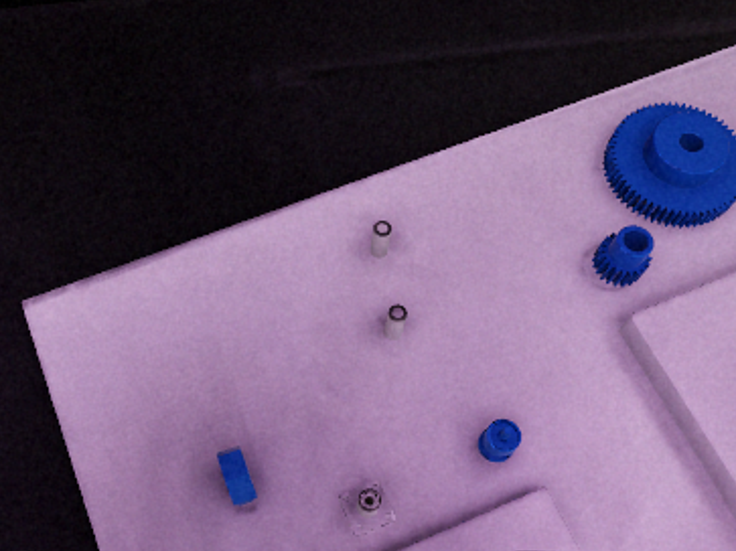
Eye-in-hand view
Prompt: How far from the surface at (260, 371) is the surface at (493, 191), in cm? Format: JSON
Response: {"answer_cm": 13.8}

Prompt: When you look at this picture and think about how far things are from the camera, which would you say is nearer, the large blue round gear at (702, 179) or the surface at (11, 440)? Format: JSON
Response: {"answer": "surface at (11, 440)"}

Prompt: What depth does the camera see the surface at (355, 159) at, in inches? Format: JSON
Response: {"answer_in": 14.5}

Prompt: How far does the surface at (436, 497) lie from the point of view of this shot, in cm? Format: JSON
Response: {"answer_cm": 28.4}

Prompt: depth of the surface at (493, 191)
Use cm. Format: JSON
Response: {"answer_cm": 35.6}

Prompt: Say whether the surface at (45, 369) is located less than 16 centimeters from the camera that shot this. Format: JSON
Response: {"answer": false}

